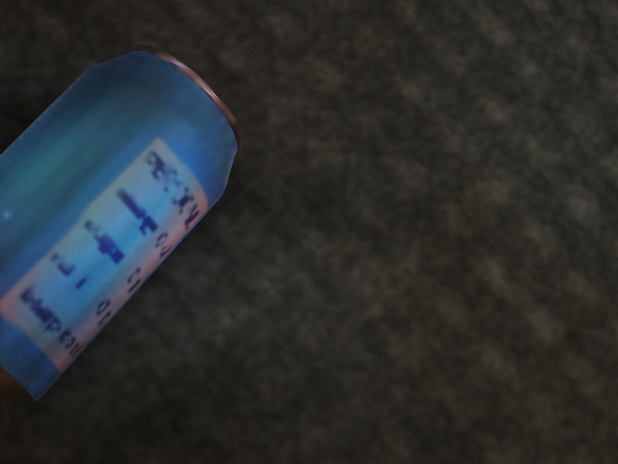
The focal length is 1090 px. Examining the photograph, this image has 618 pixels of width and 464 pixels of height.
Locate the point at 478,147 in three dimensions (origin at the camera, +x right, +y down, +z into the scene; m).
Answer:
(0.070, -0.035, 0.450)

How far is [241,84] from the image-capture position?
1.448 ft

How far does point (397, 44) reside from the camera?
0.458 metres

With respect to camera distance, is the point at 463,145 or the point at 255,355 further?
the point at 463,145

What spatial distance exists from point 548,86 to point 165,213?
0.189m

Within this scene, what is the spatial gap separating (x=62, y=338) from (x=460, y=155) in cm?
18.4

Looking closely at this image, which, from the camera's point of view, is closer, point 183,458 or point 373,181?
point 183,458

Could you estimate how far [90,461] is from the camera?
389mm

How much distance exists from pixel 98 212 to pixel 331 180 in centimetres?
11.6

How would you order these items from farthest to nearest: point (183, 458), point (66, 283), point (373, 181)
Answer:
point (373, 181) → point (183, 458) → point (66, 283)

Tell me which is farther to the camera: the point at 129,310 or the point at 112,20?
the point at 112,20

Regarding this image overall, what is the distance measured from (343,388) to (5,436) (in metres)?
0.124

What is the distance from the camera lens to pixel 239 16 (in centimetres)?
45.0

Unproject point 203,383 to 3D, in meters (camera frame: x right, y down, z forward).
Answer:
(-0.039, 0.056, 0.404)

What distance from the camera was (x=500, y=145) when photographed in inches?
17.80

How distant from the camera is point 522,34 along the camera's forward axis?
469mm

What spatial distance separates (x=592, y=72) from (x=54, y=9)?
0.228 m

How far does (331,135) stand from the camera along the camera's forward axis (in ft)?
1.448

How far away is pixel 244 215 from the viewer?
1.396ft

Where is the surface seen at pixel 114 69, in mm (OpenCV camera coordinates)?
(-66, -55, 370)

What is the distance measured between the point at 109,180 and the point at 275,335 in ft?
0.321

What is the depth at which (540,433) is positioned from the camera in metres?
0.419

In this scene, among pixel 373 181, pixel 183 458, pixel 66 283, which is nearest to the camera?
pixel 66 283
